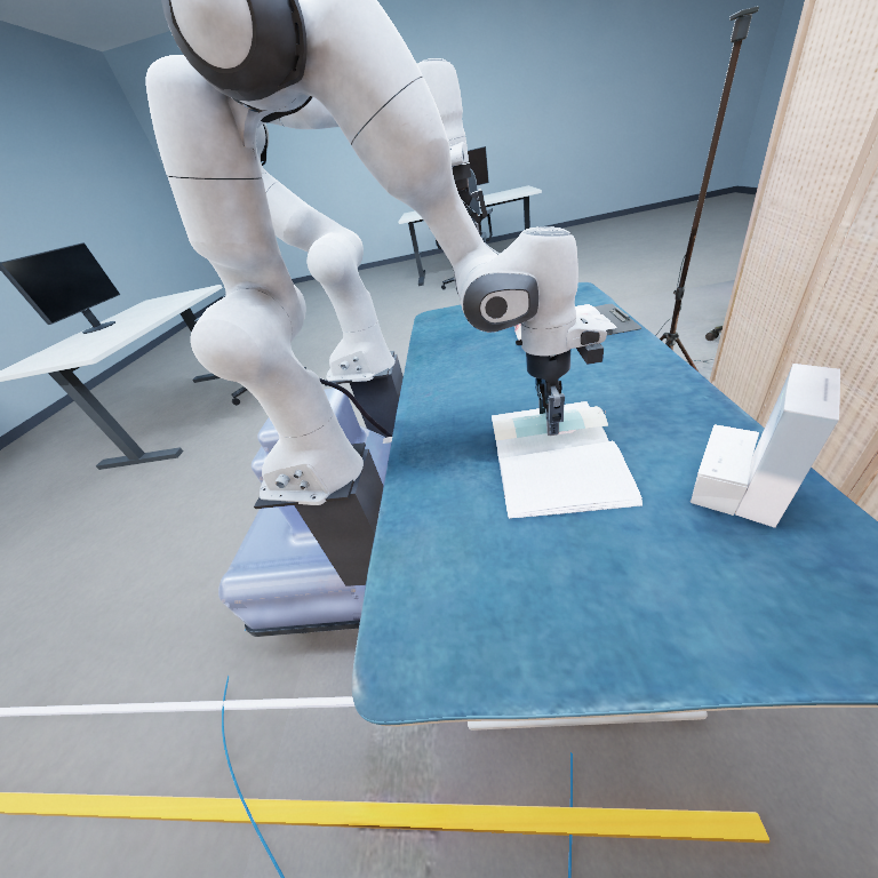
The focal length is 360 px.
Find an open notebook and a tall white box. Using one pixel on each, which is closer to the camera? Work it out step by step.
Open notebook: pixel (568, 469), depth ≈ 64.2 cm
Tall white box: pixel (785, 462), depth ≈ 45.0 cm
Depths: 45.0 < 64.2
Closer to the camera: tall white box
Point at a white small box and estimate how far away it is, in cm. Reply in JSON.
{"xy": [732, 481], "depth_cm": 50.5}
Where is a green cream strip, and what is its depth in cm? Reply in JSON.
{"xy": [507, 425], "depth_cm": 72.5}
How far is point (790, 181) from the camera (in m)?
1.238
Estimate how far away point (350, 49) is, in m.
0.368
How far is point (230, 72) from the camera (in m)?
0.342
